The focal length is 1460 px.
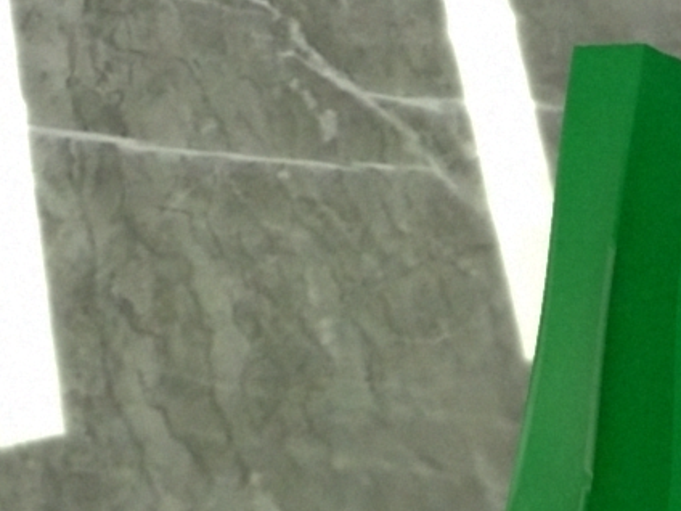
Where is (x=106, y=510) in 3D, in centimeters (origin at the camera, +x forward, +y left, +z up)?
(38.7, 6.1, -6.7)

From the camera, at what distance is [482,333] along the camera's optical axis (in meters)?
0.383

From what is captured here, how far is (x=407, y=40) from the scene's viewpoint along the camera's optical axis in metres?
0.409

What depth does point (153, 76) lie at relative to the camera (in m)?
0.420

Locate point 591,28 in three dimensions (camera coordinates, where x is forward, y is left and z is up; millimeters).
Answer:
(401, -70, 63)

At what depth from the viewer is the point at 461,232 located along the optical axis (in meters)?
0.391

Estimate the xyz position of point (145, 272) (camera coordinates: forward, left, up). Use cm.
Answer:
(40.4, 5.3, -0.5)

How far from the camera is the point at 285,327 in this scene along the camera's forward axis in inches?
15.45

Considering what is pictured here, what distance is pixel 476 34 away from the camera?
1.333 feet

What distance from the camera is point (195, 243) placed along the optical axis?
0.404 metres

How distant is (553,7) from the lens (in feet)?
1.327

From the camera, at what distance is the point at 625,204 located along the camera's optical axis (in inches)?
13.16
